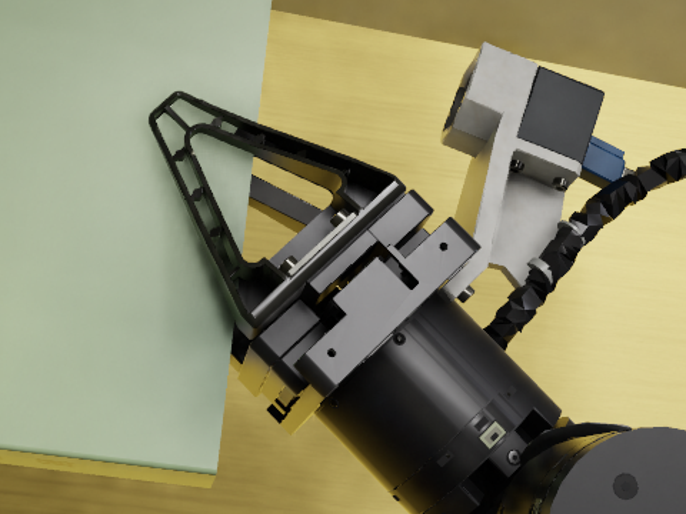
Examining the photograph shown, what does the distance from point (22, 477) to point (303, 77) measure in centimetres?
26.1

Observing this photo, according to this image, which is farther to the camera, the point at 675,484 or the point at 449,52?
the point at 449,52

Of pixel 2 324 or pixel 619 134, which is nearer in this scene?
pixel 2 324

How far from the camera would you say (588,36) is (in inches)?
19.96

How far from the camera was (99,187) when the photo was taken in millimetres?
360

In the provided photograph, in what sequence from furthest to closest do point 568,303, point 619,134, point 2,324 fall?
point 619,134, point 568,303, point 2,324

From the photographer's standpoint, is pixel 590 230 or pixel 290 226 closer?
pixel 590 230

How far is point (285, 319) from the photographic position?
1.156ft

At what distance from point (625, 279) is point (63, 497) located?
313 mm

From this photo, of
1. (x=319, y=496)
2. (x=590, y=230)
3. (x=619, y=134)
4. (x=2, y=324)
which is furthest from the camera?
(x=619, y=134)

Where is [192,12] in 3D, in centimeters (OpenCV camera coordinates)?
(-4.8, -7.7, 38.1)

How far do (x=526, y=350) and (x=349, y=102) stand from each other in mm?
168

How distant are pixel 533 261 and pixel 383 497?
0.235m

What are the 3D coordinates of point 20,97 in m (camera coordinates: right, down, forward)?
(-0.097, -0.048, 0.365)

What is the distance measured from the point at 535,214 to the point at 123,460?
15.6 cm

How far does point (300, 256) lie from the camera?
35.9cm

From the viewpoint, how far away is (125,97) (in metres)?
0.370

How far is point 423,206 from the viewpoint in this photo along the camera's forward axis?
35.3 centimetres

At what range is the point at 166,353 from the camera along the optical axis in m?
0.349

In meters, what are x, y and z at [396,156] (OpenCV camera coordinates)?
(0.029, -0.055, 0.658)

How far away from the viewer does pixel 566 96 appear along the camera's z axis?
398mm

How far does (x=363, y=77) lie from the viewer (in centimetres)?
67.3

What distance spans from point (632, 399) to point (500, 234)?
263 mm
